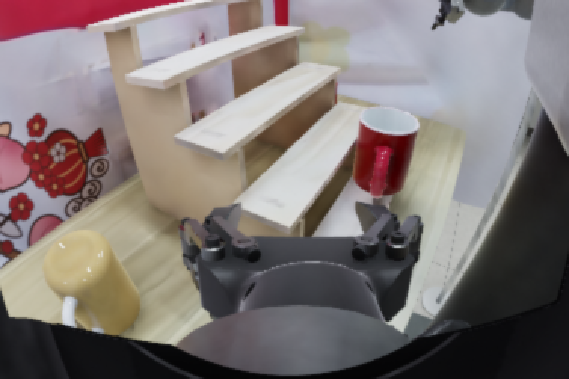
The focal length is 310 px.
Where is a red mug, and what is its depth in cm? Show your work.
Pixel: (393, 157)
Edges: (356, 148), (412, 156)
Size in pixels = sqrt((412 - 356)^2 + (156 - 148)^2) = 57 px
True size: about 7.3 cm
Distance from the camera = focal length * true size / size in pixels = 310 * 7.3 / 57 = 39.7 cm
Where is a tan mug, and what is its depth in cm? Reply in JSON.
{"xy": [112, 302], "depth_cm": 26.5}
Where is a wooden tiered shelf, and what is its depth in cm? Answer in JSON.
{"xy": [270, 114], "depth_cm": 34.2}
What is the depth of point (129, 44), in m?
0.300
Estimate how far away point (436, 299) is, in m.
1.052
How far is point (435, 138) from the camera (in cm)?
63.2
